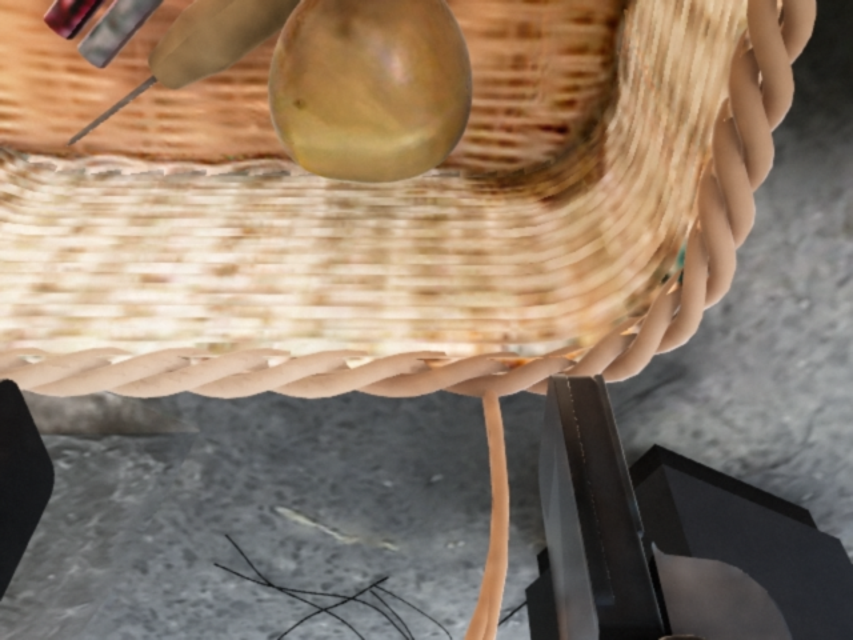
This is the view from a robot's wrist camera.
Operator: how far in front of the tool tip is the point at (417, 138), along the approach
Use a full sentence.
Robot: In the gripper's forward direction, the gap from the tips to the point at (417, 138) measures 5.0 inches.
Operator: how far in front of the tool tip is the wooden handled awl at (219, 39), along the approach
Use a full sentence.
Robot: In the gripper's forward direction, the gap from the tips to the wooden handled awl at (219, 39) measures 5.9 inches.
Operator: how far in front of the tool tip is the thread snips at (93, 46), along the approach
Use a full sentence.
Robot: In the gripper's forward direction, the gap from the tips to the thread snips at (93, 46) measures 6.1 inches.
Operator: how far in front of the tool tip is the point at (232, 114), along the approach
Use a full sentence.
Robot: In the gripper's forward direction, the gap from the tips to the point at (232, 114) measures 6.5 inches.
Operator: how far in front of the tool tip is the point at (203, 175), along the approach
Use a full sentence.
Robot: In the gripper's forward direction, the gap from the tips to the point at (203, 175) measures 6.4 inches.
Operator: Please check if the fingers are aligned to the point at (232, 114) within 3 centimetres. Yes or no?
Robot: No
